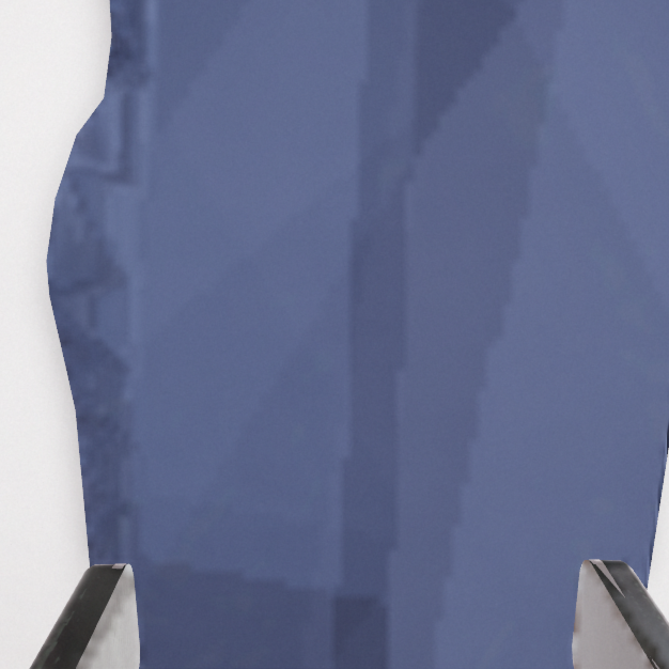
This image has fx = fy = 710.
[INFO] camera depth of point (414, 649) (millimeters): 284
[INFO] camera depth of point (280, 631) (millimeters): 281
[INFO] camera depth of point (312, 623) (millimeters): 280
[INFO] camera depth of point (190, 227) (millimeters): 240
